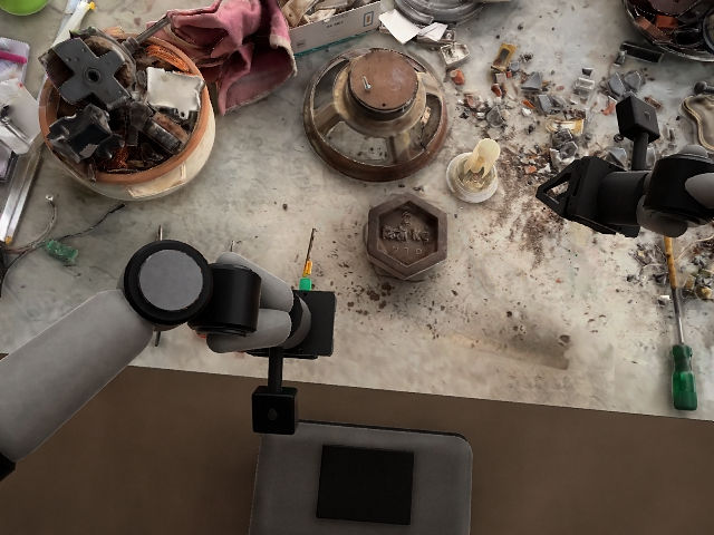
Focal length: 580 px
The distance between the lens and the dark grey cross-shaped component located at (70, 71) is 67.6 cm.
Taking the black motor located at (88, 135) as the reference, pixel (544, 270) is farther away by 12.5 cm.
Along the camera's viewing axis, the dark brown hexagonal weight located at (397, 222) is 75.2 cm out.
The estimated distance from pixel (697, 340) to the black motor located at (88, 135) is 80.4 cm.
